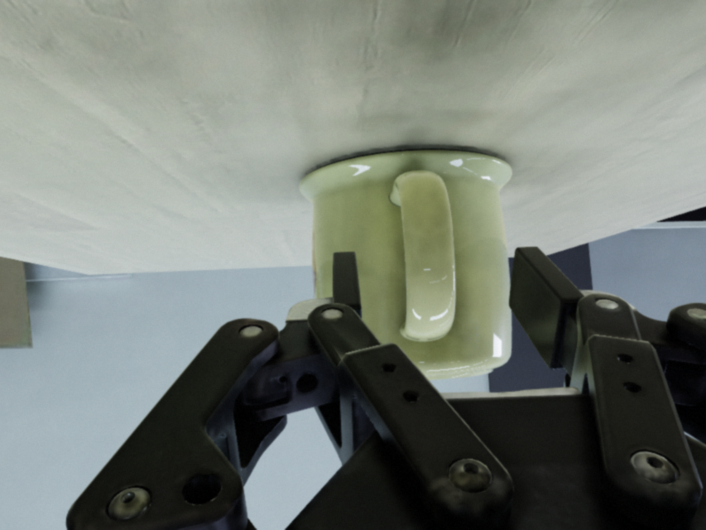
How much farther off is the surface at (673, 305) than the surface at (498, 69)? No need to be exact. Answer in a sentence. The difference in camera distance, the surface at (673, 305) minus the surface at (498, 69), is 57 in.
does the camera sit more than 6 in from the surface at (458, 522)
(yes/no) No
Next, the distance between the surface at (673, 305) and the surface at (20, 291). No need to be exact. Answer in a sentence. In the real scene, the surface at (673, 305) and the surface at (20, 291) are separated by 73 in, point to point.
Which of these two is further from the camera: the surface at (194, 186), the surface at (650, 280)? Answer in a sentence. Out of the surface at (194, 186) and the surface at (650, 280), the one further from the camera is the surface at (650, 280).
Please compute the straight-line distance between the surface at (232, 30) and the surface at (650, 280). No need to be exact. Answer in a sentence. The surface at (232, 30) and the surface at (650, 280) are 68 in apart.
